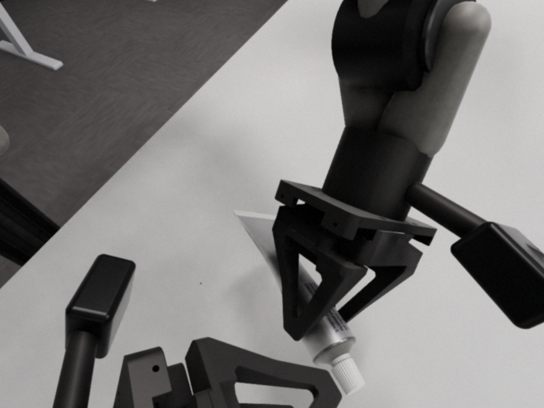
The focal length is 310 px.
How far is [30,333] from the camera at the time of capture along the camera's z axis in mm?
321

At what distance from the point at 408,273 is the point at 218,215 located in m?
0.253

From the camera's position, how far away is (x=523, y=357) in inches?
12.55

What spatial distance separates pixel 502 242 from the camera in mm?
137

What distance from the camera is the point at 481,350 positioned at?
32.1 centimetres

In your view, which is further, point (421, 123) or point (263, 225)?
point (263, 225)

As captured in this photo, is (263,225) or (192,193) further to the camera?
(192,193)

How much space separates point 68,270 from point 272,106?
1.269 feet

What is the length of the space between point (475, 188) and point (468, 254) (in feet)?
1.116

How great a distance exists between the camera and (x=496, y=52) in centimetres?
59.9

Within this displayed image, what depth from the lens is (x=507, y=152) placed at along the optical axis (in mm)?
464

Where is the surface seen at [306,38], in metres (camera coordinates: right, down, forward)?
(0.068, -0.341, 0.635)

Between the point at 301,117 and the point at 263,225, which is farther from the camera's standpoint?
the point at 301,117

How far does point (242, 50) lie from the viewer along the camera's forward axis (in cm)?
61.5

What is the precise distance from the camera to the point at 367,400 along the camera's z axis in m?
0.296

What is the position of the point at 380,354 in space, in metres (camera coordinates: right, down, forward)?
(0.107, 0.152, 0.317)

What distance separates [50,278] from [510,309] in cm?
43.1
